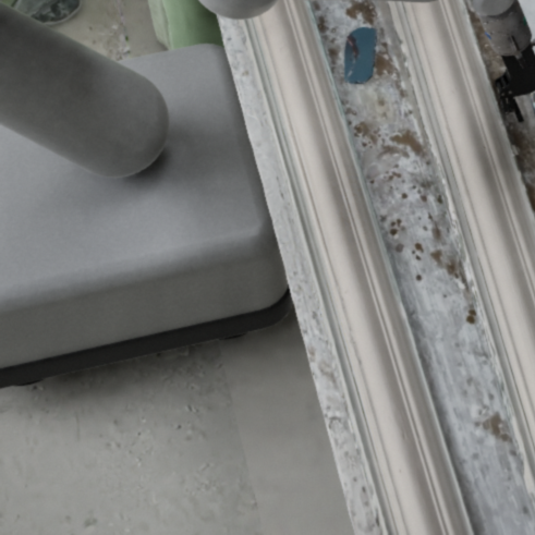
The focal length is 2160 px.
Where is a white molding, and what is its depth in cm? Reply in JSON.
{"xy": [432, 506], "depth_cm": 261.7}
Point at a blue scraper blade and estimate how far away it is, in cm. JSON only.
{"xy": [355, 58], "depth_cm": 312.1}
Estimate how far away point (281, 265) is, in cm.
356.0
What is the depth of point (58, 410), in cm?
361.9
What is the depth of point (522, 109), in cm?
305.1
